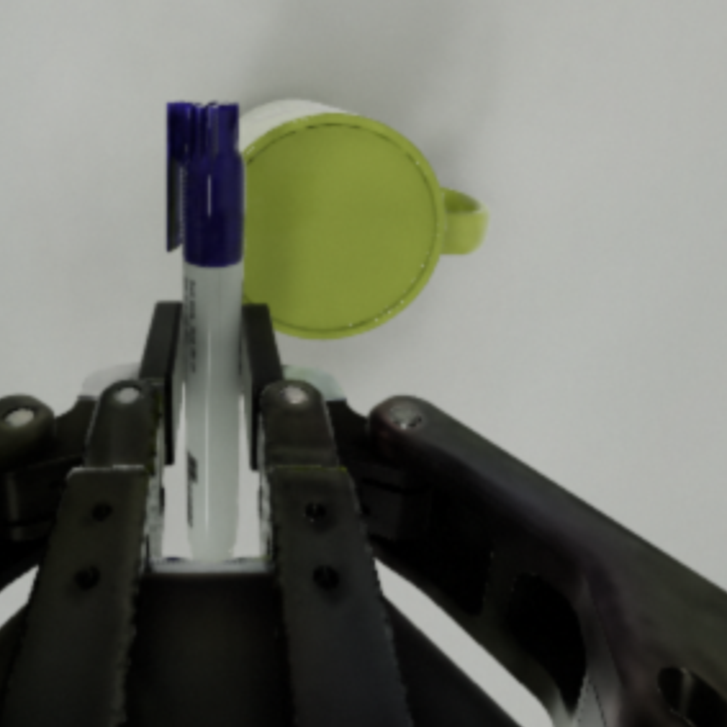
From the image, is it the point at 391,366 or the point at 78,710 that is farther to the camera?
the point at 391,366

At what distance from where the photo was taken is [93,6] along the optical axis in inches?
7.59

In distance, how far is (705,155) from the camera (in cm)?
31.8

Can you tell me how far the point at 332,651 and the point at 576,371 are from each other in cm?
32.8

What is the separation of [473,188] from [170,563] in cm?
26.3

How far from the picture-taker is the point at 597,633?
0.082m

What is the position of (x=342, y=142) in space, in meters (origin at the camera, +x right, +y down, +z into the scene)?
(-0.007, -0.076, 0.172)

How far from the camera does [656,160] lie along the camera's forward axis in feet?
1.026

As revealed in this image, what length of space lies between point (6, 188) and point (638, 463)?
405 millimetres

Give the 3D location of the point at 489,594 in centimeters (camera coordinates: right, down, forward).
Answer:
(1.5, 2.9, 9.9)

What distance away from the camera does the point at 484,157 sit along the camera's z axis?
0.940 feet

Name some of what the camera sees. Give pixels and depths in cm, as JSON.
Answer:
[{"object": "white marker", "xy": [219, 515], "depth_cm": 15.8}]

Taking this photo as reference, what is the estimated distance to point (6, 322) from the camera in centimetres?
26.1

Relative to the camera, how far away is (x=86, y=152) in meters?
0.227

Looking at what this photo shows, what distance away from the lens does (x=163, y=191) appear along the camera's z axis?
0.814 ft

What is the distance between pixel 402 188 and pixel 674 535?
0.344 meters
